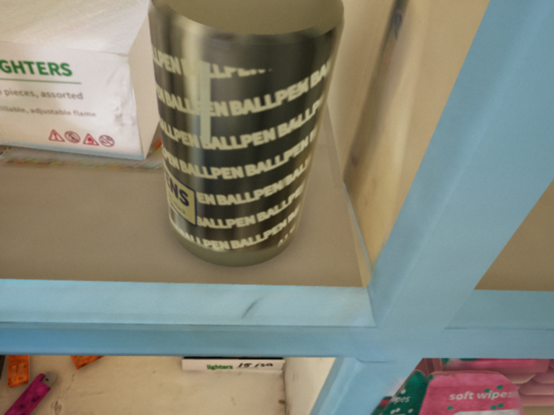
Operator: Which object lies further away from the lens, pixel (75, 30) or the orange lighter @ (15, 376)?
Robot: the orange lighter @ (15, 376)
Operator: In this picture, how far from the camera is the magenta lighter @ (31, 395)?
Robot: ~583 millimeters
Operator: Which is nearest the camera out of pixel (125, 155) and pixel (521, 361)?
Robot: pixel (125, 155)
Operator: Farther one, pixel (218, 256) or pixel (41, 137)?
Robot: pixel (41, 137)
Operator: Looking at this photo, what's the depth of pixel (118, 78)?
Robot: ~299 millimeters
Operator: the depth at pixel (255, 143)?
Robot: ~223 millimeters
Operator: What is the Euclidean distance between the orange lighter @ (15, 376) and the magenta lighter @ (31, 395)?
Robot: ~35 millimeters
Operator: What's the as-the-crow-flies distance from pixel (255, 143) to pixel (118, 78)?
Robot: ~128 millimeters
